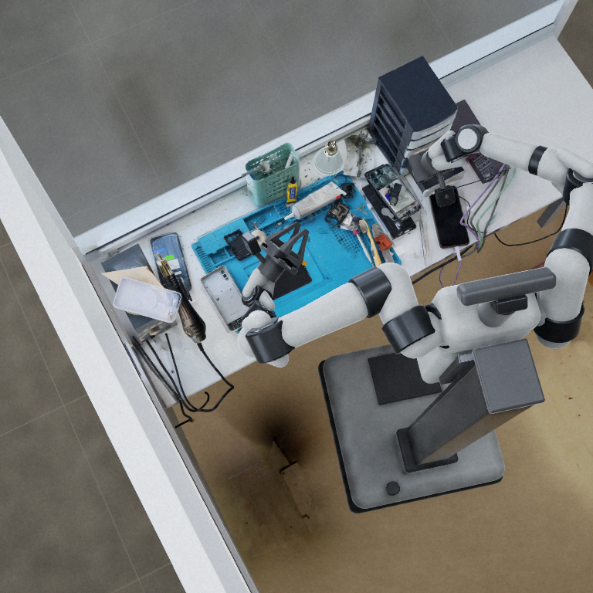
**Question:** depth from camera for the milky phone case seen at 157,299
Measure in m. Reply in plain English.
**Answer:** The camera depth at the milky phone case seen at 157,299 is 2.10 meters.

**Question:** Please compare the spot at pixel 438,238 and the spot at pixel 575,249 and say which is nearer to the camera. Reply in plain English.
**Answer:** Checking the spot at pixel 438,238 against the spot at pixel 575,249, the one with less depth is the spot at pixel 575,249.

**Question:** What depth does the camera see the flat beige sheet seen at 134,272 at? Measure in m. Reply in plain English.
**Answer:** The camera sees the flat beige sheet seen at 134,272 at a depth of 2.12 meters.

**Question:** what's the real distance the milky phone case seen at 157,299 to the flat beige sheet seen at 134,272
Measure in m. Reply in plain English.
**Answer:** The distance separating the milky phone case seen at 157,299 and the flat beige sheet seen at 134,272 is roughly 0.09 meters.

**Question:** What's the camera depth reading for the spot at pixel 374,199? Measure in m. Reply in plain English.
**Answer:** The spot at pixel 374,199 is at a depth of 2.38 meters.

